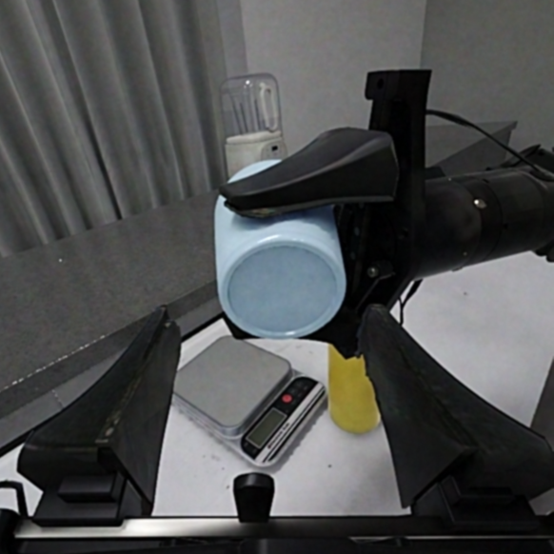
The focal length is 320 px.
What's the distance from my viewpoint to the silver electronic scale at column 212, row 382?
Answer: About 45.2 centimeters
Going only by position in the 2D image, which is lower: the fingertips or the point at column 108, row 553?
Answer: The point at column 108, row 553
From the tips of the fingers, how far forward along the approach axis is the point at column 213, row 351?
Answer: About 21.5 centimeters
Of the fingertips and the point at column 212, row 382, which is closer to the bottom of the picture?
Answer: The point at column 212, row 382
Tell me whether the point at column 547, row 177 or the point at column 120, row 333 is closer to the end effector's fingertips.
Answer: The point at column 547, row 177
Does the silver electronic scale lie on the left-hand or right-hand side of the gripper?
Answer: Left
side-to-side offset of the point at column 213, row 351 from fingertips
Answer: Left: 6.6 centimeters
